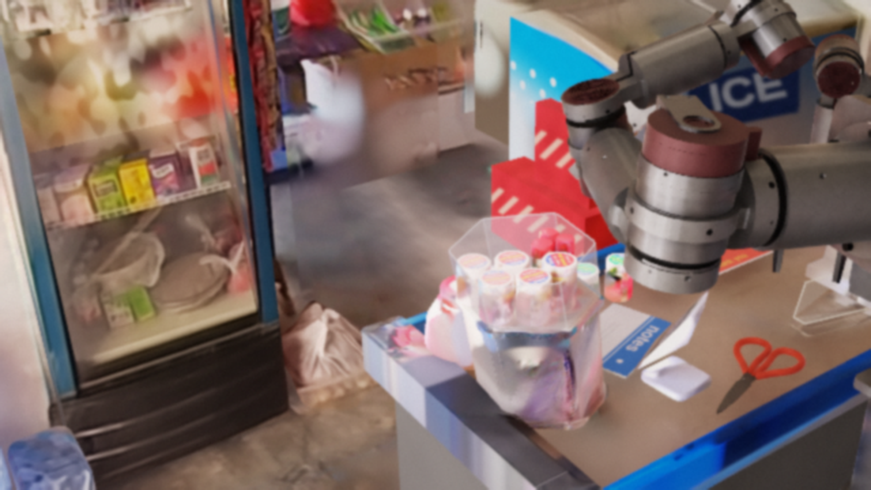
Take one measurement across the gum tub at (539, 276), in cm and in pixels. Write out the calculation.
True size ≈ 5.0 cm
Edge pixels: (515, 277), (550, 275)
Size in the image = √((550 - 515)² + (277 - 275)²) = 35 px
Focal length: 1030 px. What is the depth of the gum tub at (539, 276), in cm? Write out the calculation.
Distance = focal length · true size / size in the image = 1030 · 5.0 / 35 = 147.1 cm
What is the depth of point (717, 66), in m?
1.244
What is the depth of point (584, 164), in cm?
119.4
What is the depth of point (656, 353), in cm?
163.6
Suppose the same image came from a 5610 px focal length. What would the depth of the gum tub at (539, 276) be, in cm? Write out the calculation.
Distance = focal length · true size / size in the image = 5610 · 5.0 / 35 = 801.4 cm
